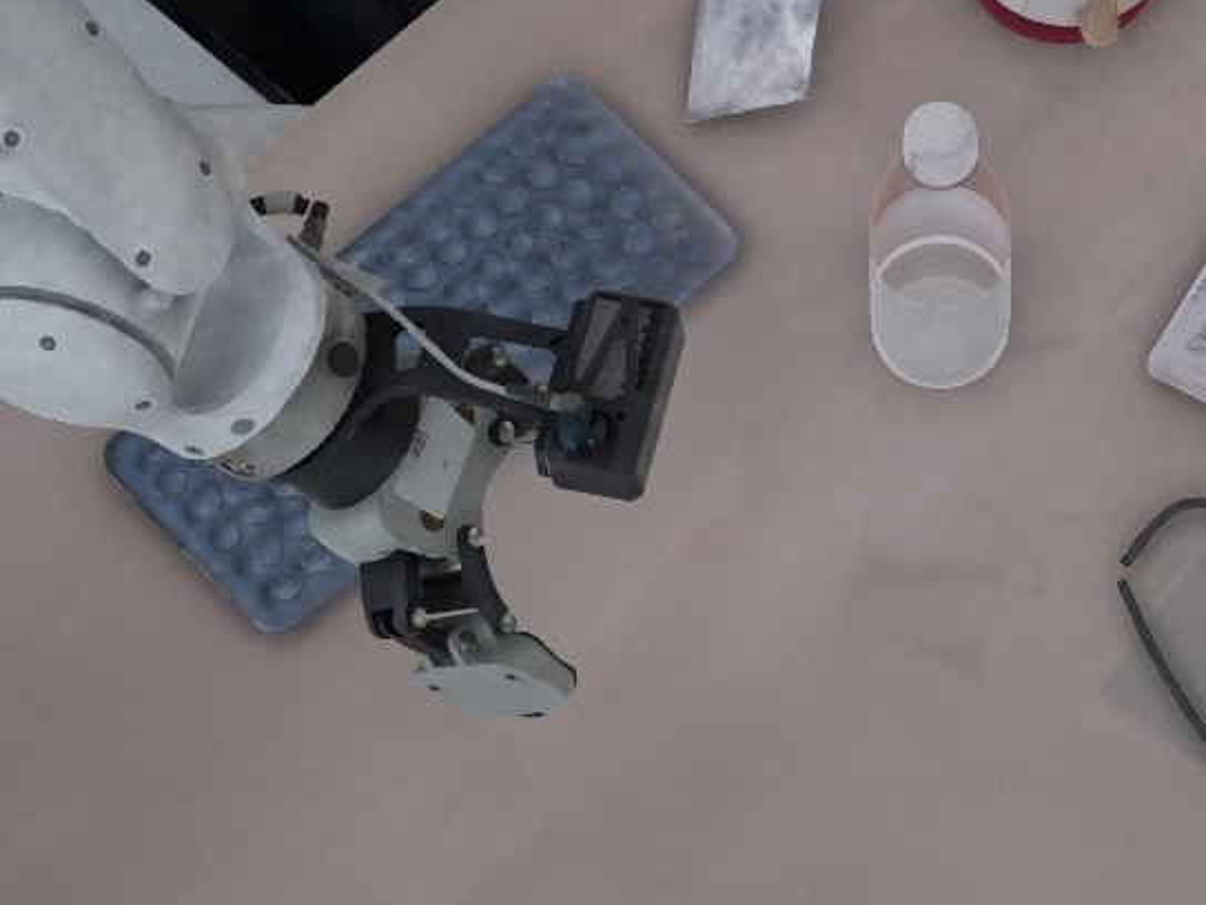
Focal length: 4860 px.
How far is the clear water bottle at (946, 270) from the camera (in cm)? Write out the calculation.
Actual size ≈ 5.8 cm
Edge pixels: (869, 270), (1010, 270)
Apparent size = 1010 - 869 = 141 px
Depth = focal length * actual size / apparent size = 4860 * 5.8 / 141 = 199.9 cm
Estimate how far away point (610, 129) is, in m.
2.108
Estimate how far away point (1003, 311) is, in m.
2.025
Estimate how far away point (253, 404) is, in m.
1.653
